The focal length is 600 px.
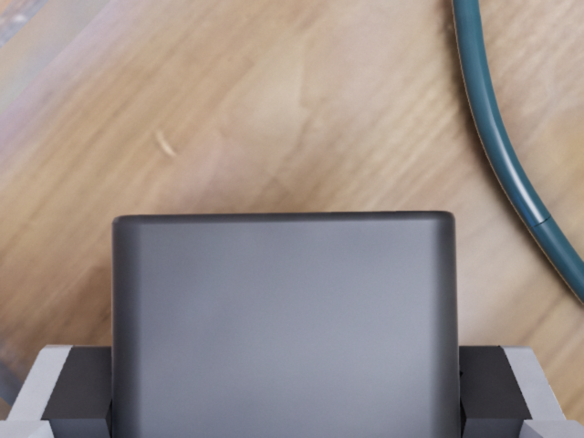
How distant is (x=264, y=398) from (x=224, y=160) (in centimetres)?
13.3

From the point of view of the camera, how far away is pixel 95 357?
0.320ft

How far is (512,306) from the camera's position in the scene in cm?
20.5

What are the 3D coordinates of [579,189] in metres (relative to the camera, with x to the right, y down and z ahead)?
(0.100, -0.010, 0.209)

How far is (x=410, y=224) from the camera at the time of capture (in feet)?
0.287

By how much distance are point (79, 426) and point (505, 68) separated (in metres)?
0.185

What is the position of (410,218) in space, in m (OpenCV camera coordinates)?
(0.017, 0.000, 0.087)

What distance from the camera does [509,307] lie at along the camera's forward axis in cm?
20.5

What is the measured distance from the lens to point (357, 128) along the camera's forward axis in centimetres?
21.1

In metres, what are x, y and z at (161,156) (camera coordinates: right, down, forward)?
(-0.046, -0.022, 0.209)

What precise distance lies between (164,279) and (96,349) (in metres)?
0.023

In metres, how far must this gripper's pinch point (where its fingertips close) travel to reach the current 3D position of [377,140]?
0.120

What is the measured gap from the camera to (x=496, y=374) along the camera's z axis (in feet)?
0.310

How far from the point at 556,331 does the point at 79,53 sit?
192 millimetres

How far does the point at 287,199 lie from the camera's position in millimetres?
208

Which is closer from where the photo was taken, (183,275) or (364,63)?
(183,275)

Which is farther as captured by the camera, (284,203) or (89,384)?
(284,203)

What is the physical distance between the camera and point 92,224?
0.679 feet

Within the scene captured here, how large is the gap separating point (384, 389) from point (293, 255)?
2.3 centimetres

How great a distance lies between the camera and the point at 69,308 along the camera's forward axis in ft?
0.669

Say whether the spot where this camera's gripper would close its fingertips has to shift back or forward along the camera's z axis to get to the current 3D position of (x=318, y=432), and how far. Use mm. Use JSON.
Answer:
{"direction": "back", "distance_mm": 21}

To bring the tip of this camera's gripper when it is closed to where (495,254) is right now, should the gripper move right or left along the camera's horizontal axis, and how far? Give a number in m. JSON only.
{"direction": "right", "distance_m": 0.071}

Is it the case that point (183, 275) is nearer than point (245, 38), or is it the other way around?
point (183, 275)

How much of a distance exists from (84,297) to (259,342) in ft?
0.443

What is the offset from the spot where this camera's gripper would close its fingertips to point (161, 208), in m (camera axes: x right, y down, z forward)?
(-0.044, -0.030, 0.100)
